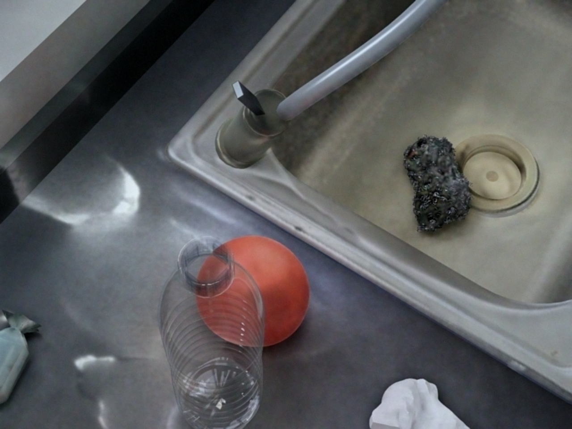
**Question:** How much distance lies between point (187, 144) and the dark grey scourer located at (433, 156), point to point?
**Answer:** Going straight from point (187, 144) to the dark grey scourer located at (433, 156) covers 11.2 inches.

**Question:** Which one is more in the foreground, point (328, 235) or the dark grey scourer located at (433, 156)?
**Answer:** The nearer to the camera, of point (328, 235) and the dark grey scourer located at (433, 156), is point (328, 235).

**Question:** Figure out whether point (488, 188) or point (20, 55) is nearer the camera.
**Answer:** Between point (20, 55) and point (488, 188), the one more in the foreground is point (20, 55).

**Question:** What's the camera's distance to point (276, 312)?
**Answer:** Seen from the camera, point (276, 312) lies at a depth of 24.4 inches.

**Question:** Distance from camera to point (187, 144): does it exceed 40 inches?
**Answer:** no

**Question:** Can you tell how far point (422, 335) is from the camera?
**Answer:** The z-distance from the camera to point (422, 335) is 26.6 inches.

**Question:** Could you work out the distance between point (422, 335) and point (328, 235)?
**Answer:** Point (328, 235) lies at a distance from point (422, 335) of about 4.2 inches.

**Question:** How much distance separates the camera from point (218, 172)?
**Answer:** Measured from the camera, point (218, 172) is 28.8 inches away.

